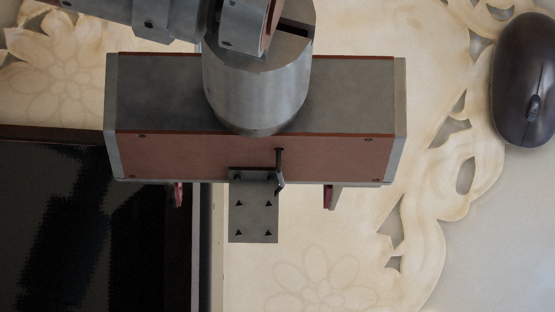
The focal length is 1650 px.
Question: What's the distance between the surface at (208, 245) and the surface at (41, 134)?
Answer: About 0.9ft

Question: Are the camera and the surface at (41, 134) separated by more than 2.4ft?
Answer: Yes

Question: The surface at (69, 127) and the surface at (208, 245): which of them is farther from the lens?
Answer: The surface at (69, 127)

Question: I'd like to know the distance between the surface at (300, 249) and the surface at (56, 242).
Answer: About 0.6ft

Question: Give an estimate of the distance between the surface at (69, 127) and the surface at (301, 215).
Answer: About 0.6ft

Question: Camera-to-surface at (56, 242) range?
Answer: About 4.1ft

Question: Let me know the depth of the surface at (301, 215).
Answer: About 4.2ft

